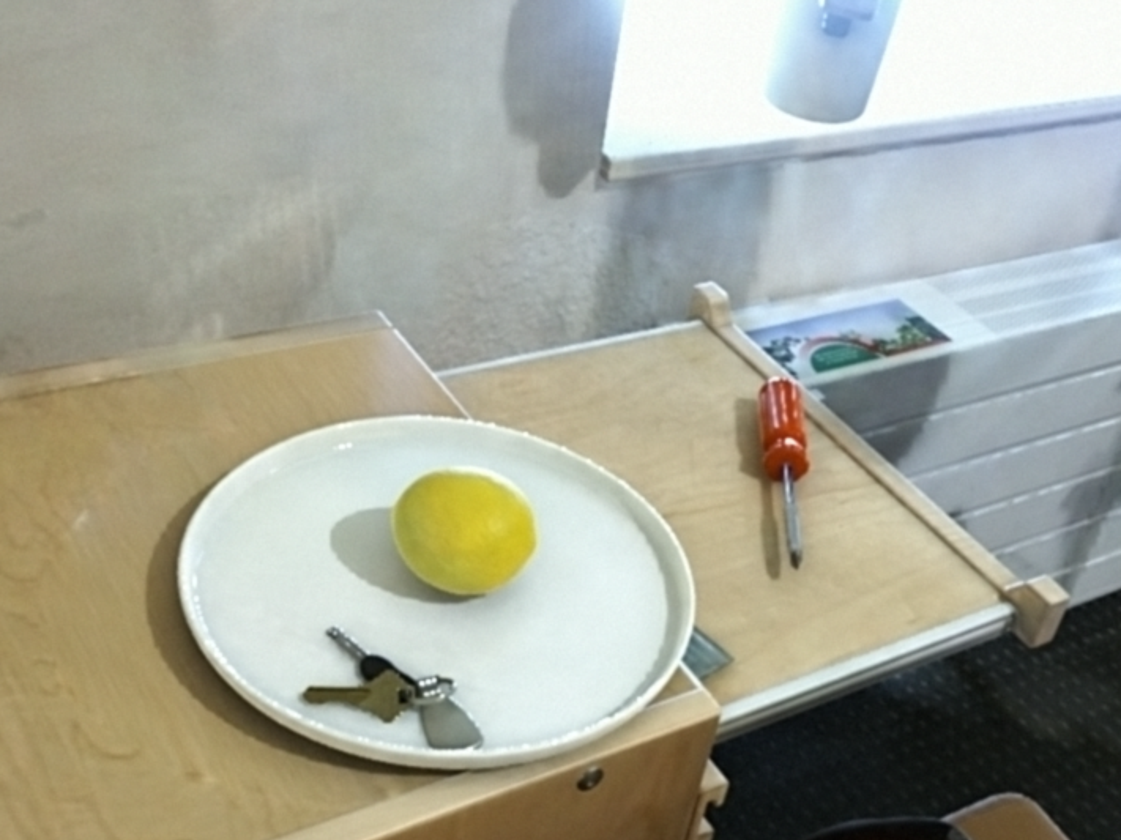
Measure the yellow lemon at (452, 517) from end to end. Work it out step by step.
Actual span ≈ 7.1 cm
Endpoints: (416, 480), (513, 578)
Span in pixels = √((513 - 416)² + (578 - 480)²) = 138 px
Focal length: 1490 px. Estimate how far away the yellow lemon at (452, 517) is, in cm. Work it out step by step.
Distance from the camera = focal length × actual span / span in pixels = 1490 × 7.1 / 138 = 76.7 cm
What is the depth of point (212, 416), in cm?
87.6
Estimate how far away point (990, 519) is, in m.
1.560
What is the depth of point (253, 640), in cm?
73.1
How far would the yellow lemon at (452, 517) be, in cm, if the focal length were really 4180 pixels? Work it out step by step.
Distance from the camera = focal length × actual span / span in pixels = 4180 × 7.1 / 138 = 215.1 cm
